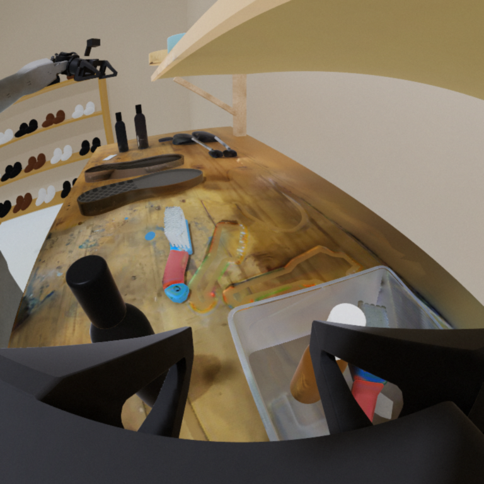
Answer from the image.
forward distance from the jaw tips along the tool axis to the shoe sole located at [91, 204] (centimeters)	32
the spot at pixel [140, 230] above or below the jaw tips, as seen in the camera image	above
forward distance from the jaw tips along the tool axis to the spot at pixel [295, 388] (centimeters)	6
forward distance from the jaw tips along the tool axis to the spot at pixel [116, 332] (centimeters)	1
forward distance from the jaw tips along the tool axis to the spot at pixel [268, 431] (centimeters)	1
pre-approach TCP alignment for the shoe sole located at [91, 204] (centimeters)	left by 28 and up by 6
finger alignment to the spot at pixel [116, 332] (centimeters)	left by 7 and down by 1
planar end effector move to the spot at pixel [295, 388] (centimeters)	right by 4 and down by 8
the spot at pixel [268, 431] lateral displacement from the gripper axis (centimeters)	right by 1
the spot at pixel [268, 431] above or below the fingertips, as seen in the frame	below
